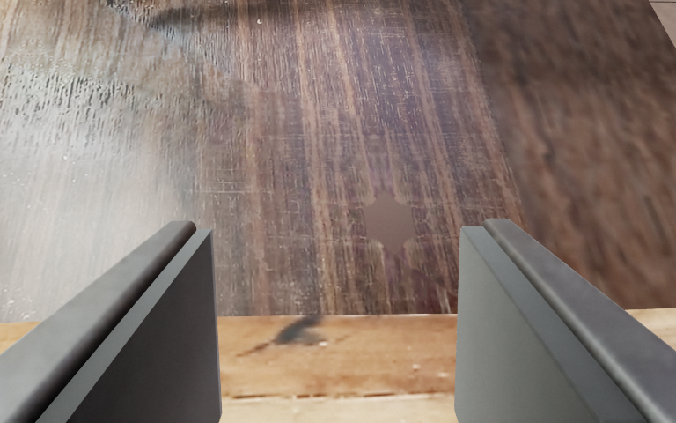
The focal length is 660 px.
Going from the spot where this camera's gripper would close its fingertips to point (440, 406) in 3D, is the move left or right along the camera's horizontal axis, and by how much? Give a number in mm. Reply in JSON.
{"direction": "right", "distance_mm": 23}

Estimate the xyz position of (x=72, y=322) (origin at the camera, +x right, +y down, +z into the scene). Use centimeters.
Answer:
(-2.3, 0.9, 5.6)

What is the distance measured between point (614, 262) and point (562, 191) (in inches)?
1.53

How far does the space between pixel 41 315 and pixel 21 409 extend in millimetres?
220

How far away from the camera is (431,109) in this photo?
0.32 meters

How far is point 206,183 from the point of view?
28.2cm

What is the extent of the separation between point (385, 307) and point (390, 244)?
0.094ft

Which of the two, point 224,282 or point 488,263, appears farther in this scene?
point 224,282

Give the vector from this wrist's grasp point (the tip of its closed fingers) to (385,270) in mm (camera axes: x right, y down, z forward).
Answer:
(19, 8, 170)

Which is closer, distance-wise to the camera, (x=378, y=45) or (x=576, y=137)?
(x=576, y=137)

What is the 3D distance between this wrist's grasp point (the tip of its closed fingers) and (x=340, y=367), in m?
0.07

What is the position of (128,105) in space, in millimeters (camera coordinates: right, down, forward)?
(-96, -49, 304)

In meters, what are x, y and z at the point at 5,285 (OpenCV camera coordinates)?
(-0.125, 0.028, 0.248)

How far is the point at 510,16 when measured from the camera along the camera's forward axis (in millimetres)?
361

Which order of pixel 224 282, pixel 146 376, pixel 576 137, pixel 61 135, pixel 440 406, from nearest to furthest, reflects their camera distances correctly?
1. pixel 146 376
2. pixel 440 406
3. pixel 224 282
4. pixel 61 135
5. pixel 576 137

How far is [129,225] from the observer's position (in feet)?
0.88

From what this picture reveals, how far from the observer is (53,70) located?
1.025 ft

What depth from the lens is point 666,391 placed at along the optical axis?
4.4 cm

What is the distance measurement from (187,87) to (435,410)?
21.4cm

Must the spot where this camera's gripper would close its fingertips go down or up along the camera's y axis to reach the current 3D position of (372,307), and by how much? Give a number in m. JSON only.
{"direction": "down", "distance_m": 0.021}

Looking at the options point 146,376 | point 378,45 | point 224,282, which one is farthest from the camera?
point 378,45

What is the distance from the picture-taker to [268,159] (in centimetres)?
29.2

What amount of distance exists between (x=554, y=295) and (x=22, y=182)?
0.26 meters

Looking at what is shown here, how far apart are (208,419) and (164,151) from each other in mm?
218

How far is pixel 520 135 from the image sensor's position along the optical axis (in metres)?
0.31

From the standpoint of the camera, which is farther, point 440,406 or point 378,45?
point 378,45

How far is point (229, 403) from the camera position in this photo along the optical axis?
0.15m
